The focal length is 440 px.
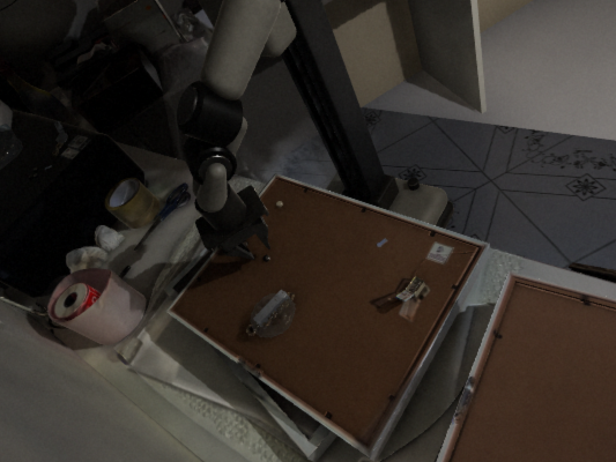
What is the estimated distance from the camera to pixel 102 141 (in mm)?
983

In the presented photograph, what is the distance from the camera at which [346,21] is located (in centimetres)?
194.3

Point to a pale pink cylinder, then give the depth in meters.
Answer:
[94, 293], 0.801 meters

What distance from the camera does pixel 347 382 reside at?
0.572 metres

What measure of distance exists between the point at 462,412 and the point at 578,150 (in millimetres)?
1555

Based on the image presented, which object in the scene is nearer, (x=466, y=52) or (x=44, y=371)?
(x=44, y=371)

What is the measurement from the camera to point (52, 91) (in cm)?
168.1

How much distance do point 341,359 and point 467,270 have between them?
0.209m

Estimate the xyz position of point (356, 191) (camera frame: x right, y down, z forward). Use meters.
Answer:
(0.167, -0.135, 1.510)

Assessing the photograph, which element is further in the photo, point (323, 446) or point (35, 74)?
point (35, 74)

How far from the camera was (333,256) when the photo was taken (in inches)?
27.42

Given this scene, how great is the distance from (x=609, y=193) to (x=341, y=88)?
1.028 meters

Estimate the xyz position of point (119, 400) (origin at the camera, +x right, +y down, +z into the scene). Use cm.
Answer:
(-29.3, 26.5, 70.2)

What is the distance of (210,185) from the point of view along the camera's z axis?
0.562m

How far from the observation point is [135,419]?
642mm

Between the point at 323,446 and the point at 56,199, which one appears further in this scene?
the point at 56,199

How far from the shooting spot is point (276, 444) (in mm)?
618

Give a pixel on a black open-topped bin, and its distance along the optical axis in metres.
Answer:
[99, 110], 1.307 metres

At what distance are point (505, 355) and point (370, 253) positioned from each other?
0.259 meters
